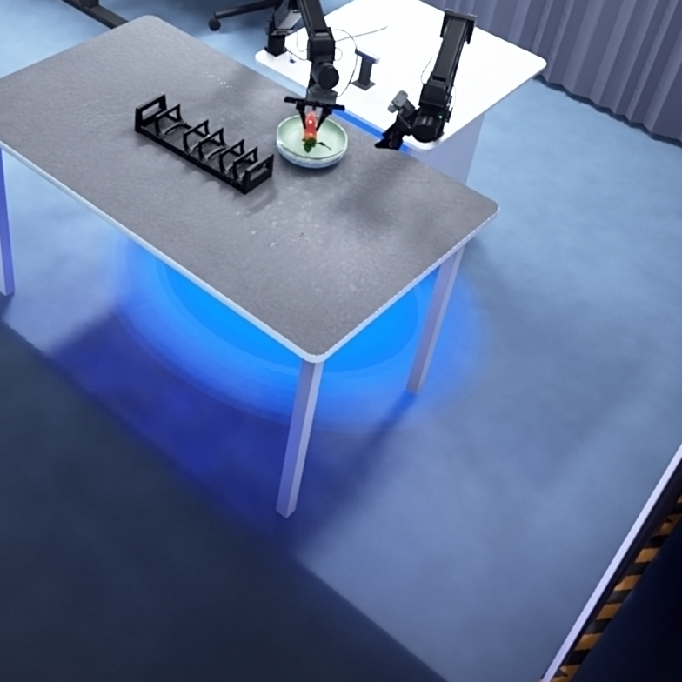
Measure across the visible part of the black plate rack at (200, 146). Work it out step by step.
Real size: about 43.0 cm
Edge pixels: (136, 107), (267, 179)
Size in pixels = sqrt((267 - 136)^2 + (179 - 107)^2) = 149 px
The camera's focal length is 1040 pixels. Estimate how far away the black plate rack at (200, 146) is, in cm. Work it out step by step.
Distance from the camera = focal length * real size / size in pixels = 1040 * 43.0 / 149 = 300.1 cm
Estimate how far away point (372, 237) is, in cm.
270.4
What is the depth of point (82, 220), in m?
3.798
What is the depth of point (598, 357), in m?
3.532
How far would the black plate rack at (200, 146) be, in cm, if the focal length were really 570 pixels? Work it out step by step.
Distance from the camera = focal length * real size / size in pixels = 570 * 43.0 / 149 = 164.5 cm
